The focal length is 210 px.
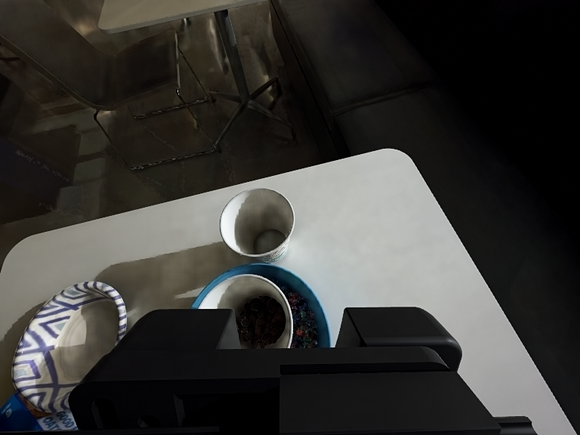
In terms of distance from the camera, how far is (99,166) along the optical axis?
4.794 feet

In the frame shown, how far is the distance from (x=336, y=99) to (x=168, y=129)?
4.258 feet

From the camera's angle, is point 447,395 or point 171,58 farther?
point 171,58

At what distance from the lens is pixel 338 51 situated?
3.141 feet

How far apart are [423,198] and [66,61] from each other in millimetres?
1593

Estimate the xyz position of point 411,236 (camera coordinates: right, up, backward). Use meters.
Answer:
(0.198, -0.030, -0.344)

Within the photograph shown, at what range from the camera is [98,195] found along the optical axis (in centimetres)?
136.4

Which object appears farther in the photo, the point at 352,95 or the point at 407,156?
the point at 352,95

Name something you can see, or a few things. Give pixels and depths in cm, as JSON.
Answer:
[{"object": "paper cup", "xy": [263, 211], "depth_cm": 31.2}, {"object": "chair", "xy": [27, 36], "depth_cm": 86.6}]

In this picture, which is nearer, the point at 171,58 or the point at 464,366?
the point at 464,366

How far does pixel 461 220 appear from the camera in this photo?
608 millimetres

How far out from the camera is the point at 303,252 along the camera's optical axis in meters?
0.345

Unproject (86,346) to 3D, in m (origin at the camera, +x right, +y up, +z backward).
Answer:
(-0.299, -0.189, -0.310)

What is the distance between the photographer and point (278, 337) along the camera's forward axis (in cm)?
27.2

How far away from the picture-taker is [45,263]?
368 millimetres

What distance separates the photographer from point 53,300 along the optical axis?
1.003 ft

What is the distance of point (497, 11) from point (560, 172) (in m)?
0.516

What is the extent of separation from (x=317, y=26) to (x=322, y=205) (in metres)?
1.157
